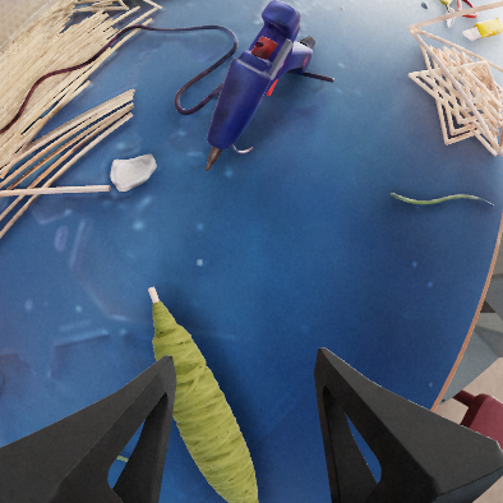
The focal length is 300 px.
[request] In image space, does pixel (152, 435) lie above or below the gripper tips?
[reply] Below
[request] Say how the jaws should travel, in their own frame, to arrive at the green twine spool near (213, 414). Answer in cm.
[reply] Left: 1.7 cm / down: 6.5 cm / forward: 2.5 cm
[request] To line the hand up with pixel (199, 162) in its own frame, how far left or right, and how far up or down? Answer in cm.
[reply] Left: 3.5 cm / up: 6.2 cm
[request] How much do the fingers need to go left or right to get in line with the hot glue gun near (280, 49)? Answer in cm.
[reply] Right: 2.1 cm
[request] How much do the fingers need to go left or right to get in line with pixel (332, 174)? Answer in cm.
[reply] Right: 6.6 cm
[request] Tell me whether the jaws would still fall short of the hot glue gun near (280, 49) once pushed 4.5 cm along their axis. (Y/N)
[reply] Y
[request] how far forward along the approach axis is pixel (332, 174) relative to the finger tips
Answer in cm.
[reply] 13.9 cm
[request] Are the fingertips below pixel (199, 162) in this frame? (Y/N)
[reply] Y
